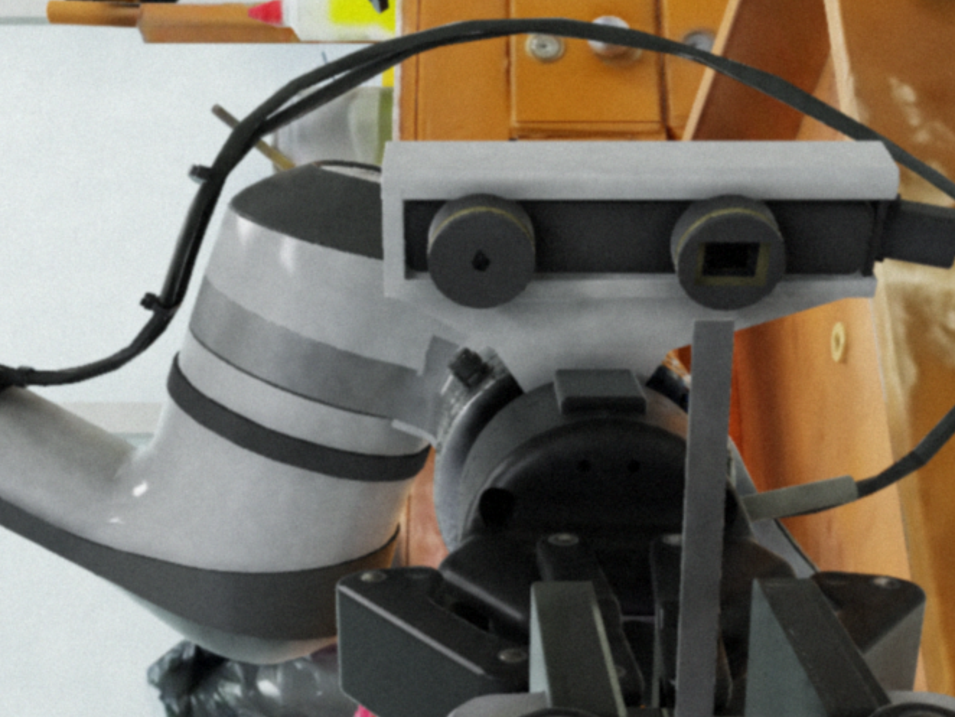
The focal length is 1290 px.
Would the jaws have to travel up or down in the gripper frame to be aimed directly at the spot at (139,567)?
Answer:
down
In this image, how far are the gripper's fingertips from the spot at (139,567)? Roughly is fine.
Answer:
12 inches
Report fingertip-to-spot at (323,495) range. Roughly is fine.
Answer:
10 inches
